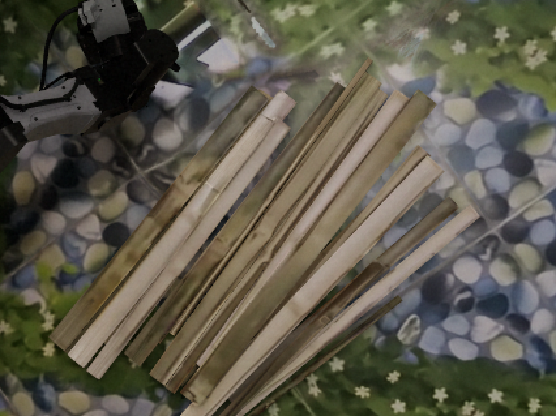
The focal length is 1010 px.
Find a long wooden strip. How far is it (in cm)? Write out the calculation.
Position in the image: (260, 230)
Edge pixels: (156, 380), (374, 77)
Size in pixels = √((374 − 156)² + (380 − 77)²) = 373 px
Actual size ≈ 62.9 cm
Depth = focal length × actual size / size in pixels = 1010 × 62.9 / 373 = 170.3 cm
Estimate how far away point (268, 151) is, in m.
1.70
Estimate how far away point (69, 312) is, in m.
1.76
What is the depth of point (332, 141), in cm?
168.9
